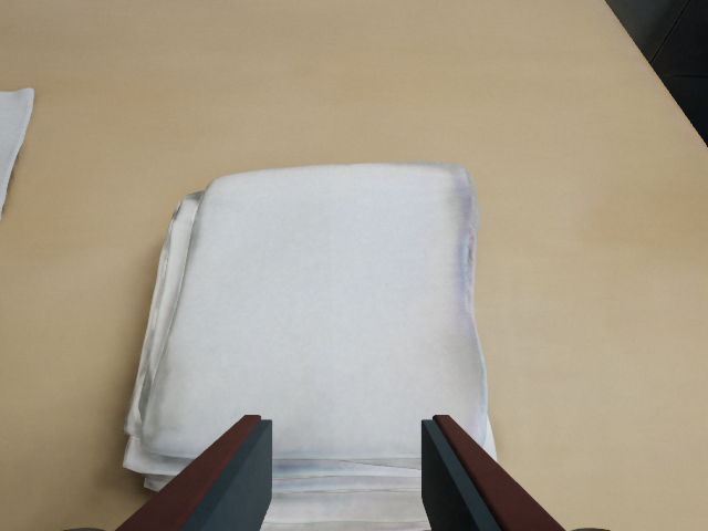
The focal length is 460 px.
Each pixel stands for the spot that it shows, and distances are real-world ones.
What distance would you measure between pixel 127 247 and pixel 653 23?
2.681 ft

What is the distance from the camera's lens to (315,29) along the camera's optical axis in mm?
477

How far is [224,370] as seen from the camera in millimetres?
203

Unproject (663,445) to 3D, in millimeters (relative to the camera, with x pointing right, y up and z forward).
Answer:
(172, -100, 253)

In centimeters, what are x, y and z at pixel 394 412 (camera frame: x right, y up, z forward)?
(1.7, -6.3, 19.6)

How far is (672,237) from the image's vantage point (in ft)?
1.12

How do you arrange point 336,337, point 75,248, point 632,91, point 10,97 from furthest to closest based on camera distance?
point 632,91 > point 10,97 > point 75,248 > point 336,337

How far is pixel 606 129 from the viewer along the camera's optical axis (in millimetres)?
411

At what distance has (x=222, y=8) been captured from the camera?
1.605ft

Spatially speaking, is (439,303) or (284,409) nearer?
(284,409)

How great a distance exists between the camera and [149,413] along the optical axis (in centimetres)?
19.6

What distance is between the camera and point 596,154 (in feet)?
1.28

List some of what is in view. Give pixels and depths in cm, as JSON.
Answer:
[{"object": "folded white towel", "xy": [319, 350], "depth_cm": 21.1}]

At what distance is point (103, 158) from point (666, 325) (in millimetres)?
419

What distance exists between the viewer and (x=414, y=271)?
23.7 centimetres

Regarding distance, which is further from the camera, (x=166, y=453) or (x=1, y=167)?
(x=1, y=167)

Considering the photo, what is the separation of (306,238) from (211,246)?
51 millimetres

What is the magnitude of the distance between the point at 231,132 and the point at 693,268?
0.37 metres
